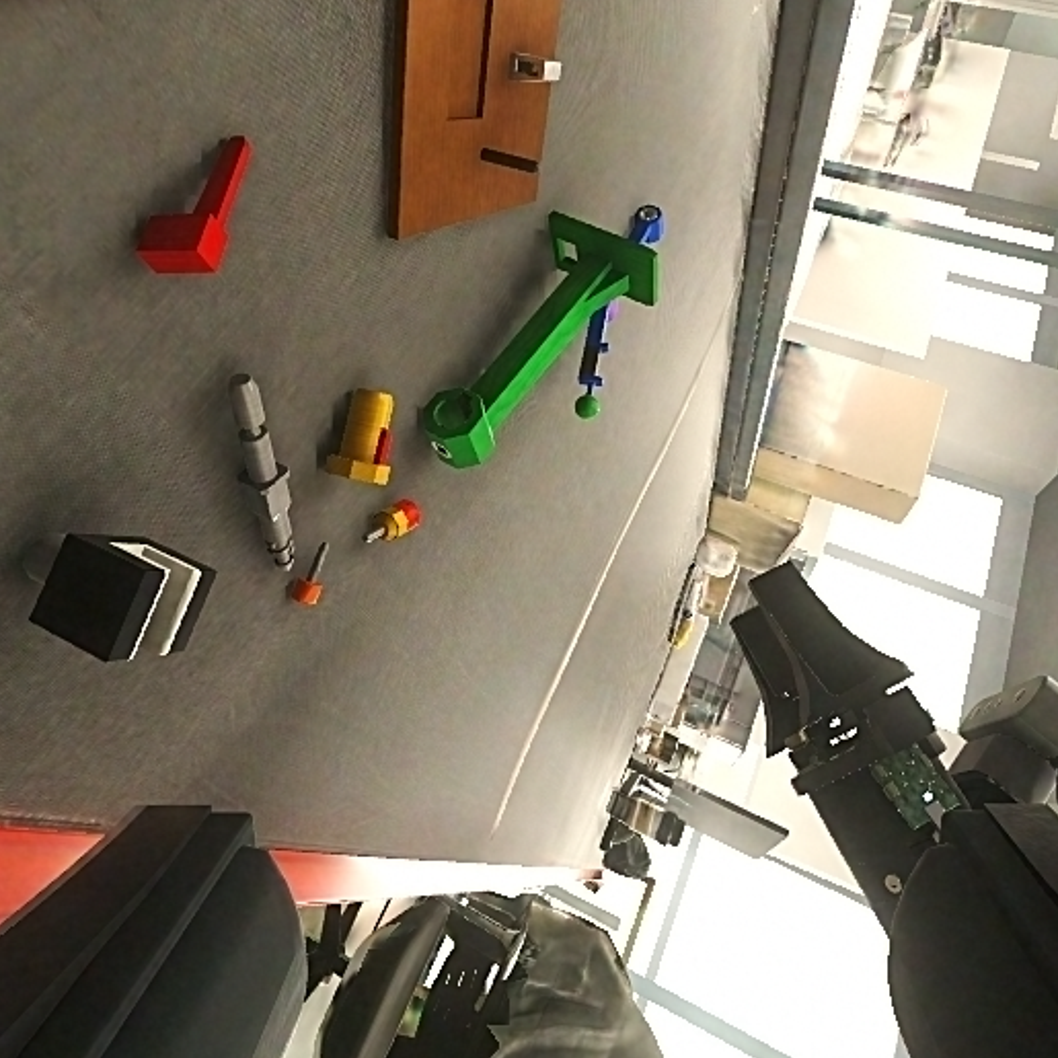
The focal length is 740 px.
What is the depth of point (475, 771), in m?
0.720
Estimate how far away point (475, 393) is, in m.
0.421
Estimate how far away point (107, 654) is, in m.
0.196
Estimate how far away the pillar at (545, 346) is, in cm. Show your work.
Real size ≈ 16.8 cm
Edge pixels: (468, 466), (618, 234)
Size in the image = √((618 − 468)² + (466 − 234)²) = 276 px
Distance = focal length × real size ÷ size in the image = 740 × 16.8 ÷ 276 = 45.0 cm
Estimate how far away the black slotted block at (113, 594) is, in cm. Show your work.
Real size ≈ 5.1 cm
Edge pixels: (26, 555), (192, 630)
Size in the image = √((192 − 26)² + (630 − 555)²) = 182 px
Distance = focal length × real size ÷ size in the image = 740 × 5.1 ÷ 182 = 20.7 cm
